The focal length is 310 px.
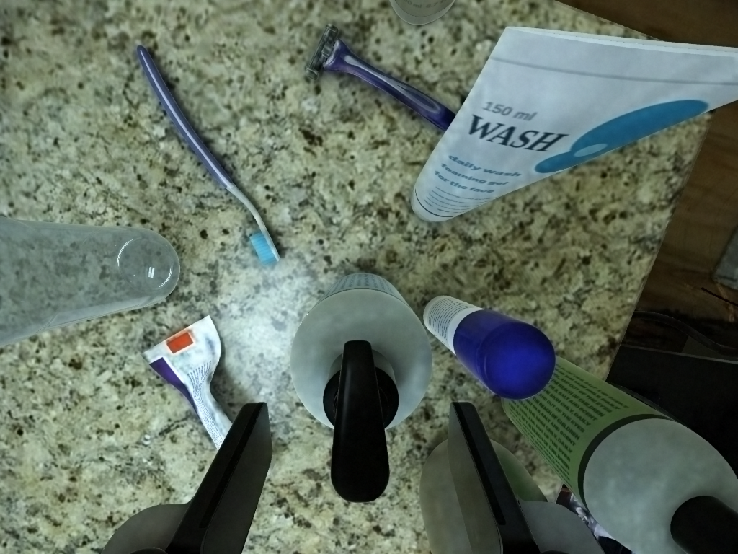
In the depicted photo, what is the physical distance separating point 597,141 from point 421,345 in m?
0.092

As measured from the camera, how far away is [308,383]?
0.129m

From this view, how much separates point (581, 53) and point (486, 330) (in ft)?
0.361

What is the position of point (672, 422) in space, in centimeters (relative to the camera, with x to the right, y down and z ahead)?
(15.2, 7.3, 15.6)

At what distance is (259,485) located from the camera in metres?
0.084

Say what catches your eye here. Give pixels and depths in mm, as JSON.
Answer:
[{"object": "clear bottle", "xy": [99, 283], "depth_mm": 170}, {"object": "purple razor", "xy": [427, 105], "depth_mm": 228}, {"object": "toothbrush", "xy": [265, 254], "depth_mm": 237}]

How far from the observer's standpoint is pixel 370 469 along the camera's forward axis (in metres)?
0.072

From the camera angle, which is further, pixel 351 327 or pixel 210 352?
pixel 210 352

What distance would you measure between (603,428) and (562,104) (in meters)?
0.169

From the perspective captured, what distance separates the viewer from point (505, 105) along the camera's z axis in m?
0.075

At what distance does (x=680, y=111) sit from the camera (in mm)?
73

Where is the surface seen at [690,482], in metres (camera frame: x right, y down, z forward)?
(0.139, 0.089, 0.135)

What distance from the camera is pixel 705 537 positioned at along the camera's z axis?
123 mm

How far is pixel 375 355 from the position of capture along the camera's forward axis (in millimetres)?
119

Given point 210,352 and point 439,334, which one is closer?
point 439,334

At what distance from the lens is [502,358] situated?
0.137 m
